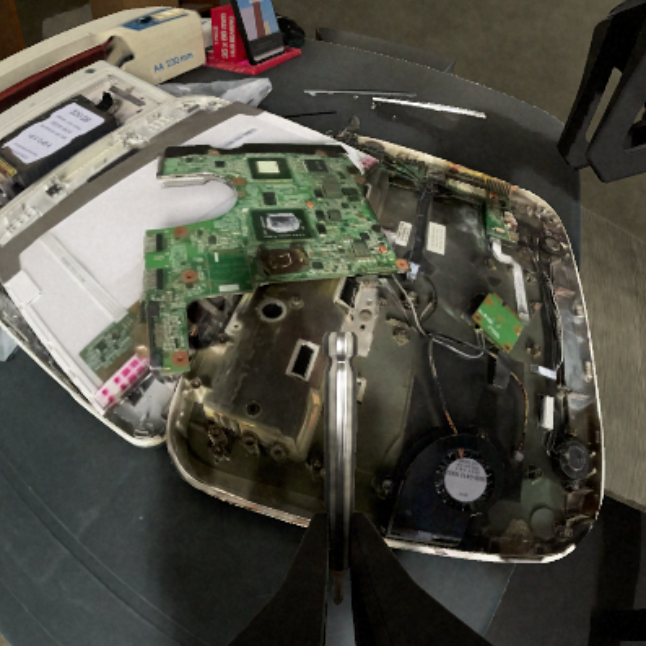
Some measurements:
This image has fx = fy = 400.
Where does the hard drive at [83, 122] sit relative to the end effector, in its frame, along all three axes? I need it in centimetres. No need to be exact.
21 cm left, then 16 cm up, then 24 cm forward
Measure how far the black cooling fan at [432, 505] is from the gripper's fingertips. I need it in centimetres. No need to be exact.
~8 cm
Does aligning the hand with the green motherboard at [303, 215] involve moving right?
no
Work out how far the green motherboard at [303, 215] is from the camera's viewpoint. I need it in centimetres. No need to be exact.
~22 cm
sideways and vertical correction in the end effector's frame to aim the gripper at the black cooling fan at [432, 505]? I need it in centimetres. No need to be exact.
4 cm right, then 4 cm down
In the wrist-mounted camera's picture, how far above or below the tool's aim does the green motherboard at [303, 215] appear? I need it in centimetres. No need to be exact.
7 cm up
